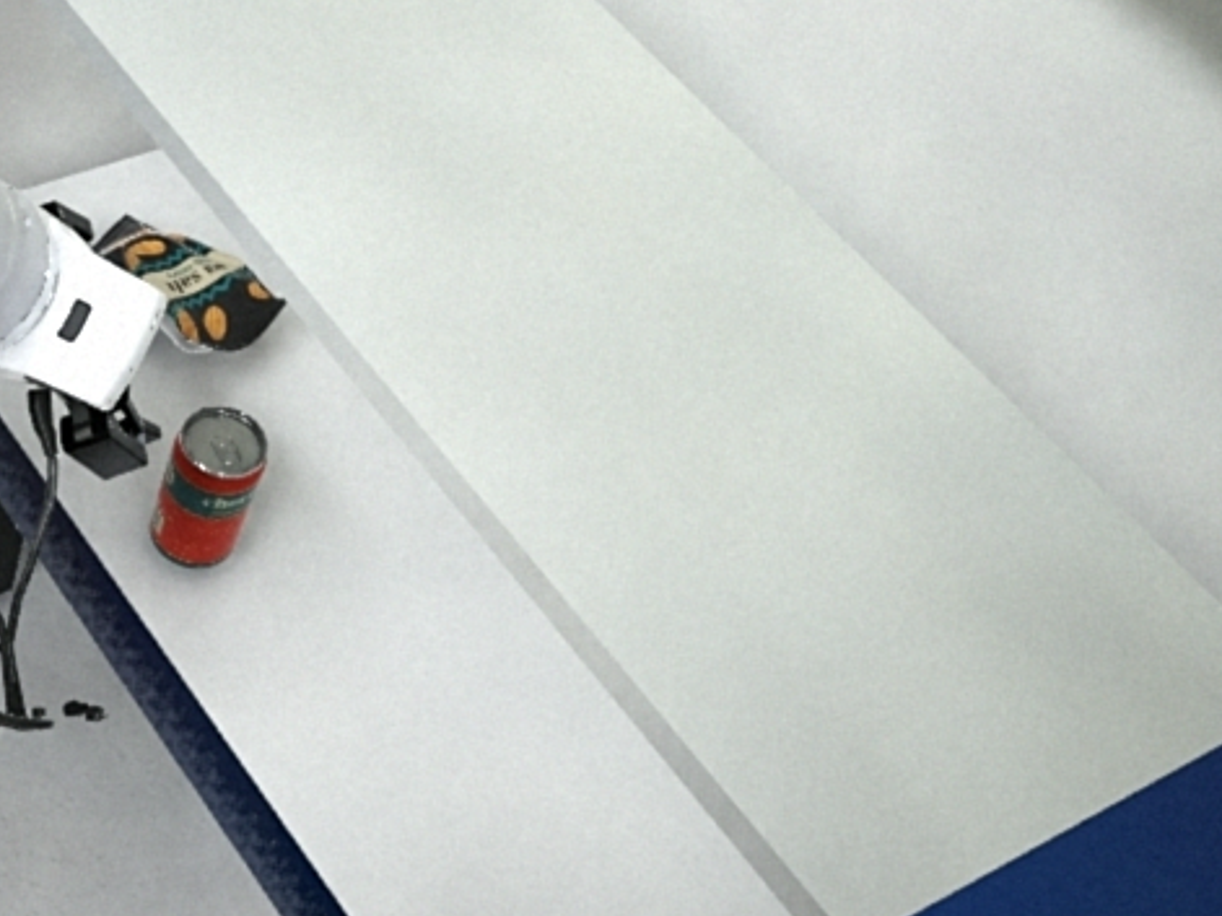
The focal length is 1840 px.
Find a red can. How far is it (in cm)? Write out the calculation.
Location: (237, 445)
Edges: (181, 567), (235, 407)
Span in pixels = √((235 − 181)² + (567 − 407)²) = 169 px
Actual span ≈ 10.9 cm
Distance from the camera = focal length × actual span ÷ span in pixels = 1840 × 10.9 ÷ 169 = 118.7 cm
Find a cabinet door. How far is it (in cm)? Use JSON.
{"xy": [1210, 852], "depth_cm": 26.7}
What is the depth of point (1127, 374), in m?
0.93
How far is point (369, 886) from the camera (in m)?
1.05
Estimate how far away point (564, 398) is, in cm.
89.7
